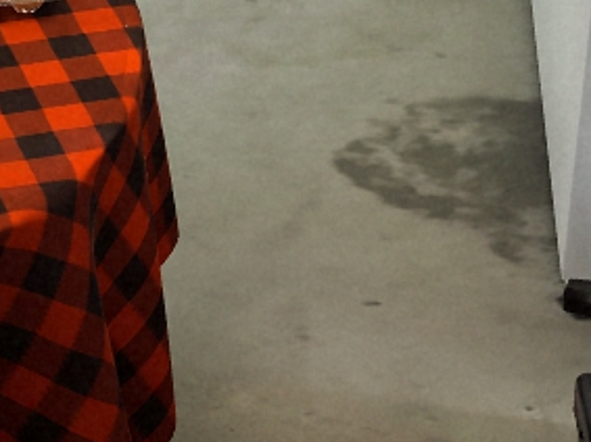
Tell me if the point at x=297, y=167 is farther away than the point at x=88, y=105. Yes
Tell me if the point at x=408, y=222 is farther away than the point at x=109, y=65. Yes
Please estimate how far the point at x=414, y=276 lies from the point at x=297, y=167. About 0.27 metres
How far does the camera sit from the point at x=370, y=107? About 5.03 metres
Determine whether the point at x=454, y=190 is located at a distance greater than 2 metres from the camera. Yes
